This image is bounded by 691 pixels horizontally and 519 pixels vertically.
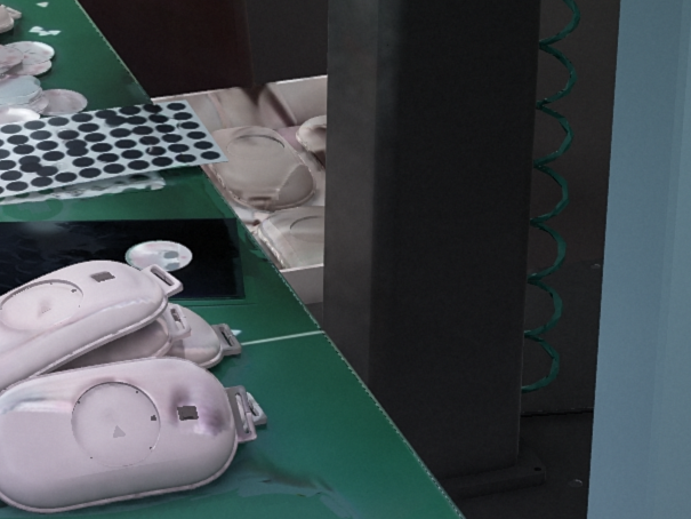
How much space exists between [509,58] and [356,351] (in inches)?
11.71

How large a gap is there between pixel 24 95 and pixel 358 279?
1.043ft

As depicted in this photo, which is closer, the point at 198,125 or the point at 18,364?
the point at 18,364

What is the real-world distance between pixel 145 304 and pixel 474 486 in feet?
2.06

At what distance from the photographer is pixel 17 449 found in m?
2.17

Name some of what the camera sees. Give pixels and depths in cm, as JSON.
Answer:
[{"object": "pale pink plastic housing", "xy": [16, 349], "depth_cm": 222.0}]

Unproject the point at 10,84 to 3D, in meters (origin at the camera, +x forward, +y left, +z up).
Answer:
(2.767, 0.281, 0.147)

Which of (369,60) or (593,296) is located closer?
(369,60)

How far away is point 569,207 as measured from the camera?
4.27 m

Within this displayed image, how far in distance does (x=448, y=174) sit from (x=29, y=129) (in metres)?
0.34

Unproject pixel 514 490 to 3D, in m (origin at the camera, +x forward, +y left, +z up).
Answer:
(2.828, -0.145, -0.199)

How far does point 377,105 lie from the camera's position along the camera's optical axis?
2.64 m

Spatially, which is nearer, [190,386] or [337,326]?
[190,386]

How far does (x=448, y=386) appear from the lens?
109.32 inches

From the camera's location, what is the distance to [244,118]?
349.2cm

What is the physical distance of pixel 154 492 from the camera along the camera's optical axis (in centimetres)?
219.4

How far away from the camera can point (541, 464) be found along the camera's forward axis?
9.332ft

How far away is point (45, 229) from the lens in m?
2.54
